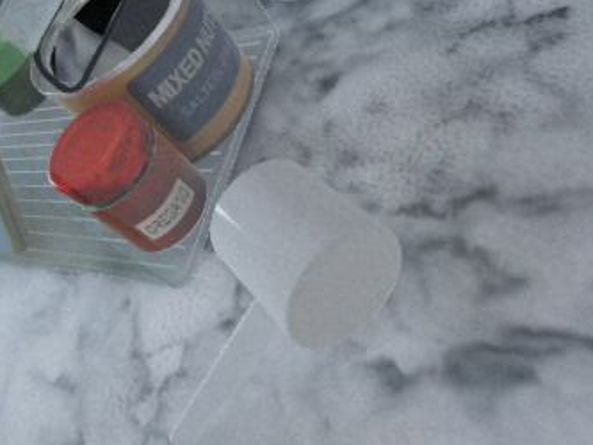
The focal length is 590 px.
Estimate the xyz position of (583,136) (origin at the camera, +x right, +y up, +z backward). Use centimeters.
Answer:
(9.2, 2.9, -20.5)

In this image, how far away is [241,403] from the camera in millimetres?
213

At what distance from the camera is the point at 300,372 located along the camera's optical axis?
208mm

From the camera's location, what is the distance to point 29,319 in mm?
281

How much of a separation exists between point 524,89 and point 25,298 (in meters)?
0.244

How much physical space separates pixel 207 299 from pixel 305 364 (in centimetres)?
5.2

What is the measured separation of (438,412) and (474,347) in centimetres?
2.2

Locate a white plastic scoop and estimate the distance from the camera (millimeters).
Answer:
(305, 242), 176 millimeters

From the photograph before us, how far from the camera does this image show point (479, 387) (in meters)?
0.183

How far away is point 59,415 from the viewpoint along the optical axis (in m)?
0.245

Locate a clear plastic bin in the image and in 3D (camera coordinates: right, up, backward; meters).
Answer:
(180, 25), at (-0.047, 0.080, -0.230)

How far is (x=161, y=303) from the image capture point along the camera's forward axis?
0.249 m

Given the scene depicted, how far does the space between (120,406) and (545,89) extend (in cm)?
19.7

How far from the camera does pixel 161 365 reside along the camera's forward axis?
235mm

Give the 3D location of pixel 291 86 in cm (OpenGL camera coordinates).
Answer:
(-0.3, 6.5, -27.7)

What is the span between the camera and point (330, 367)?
205 mm
